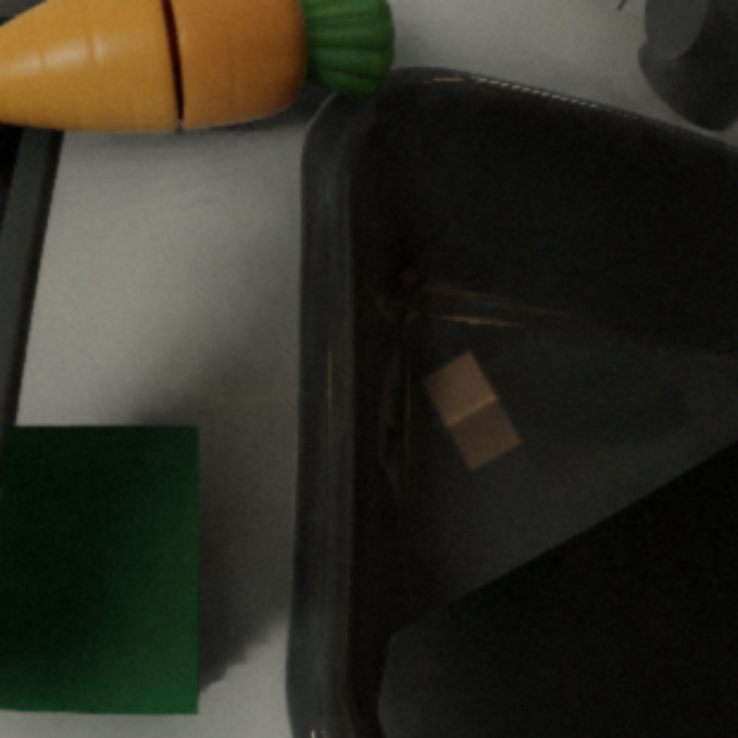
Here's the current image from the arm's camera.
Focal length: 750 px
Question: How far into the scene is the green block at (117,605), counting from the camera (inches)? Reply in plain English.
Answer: The depth is 3.4 inches.

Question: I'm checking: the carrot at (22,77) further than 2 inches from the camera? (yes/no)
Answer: yes

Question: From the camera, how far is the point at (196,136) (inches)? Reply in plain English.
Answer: 6.3 inches or so.

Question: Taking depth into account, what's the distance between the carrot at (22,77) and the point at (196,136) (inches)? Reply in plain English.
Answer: Close to 1.7 inches.

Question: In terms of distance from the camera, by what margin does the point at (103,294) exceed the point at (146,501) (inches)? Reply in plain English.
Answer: The gap is 1.9 inches.

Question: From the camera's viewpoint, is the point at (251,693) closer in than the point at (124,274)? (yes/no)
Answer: yes

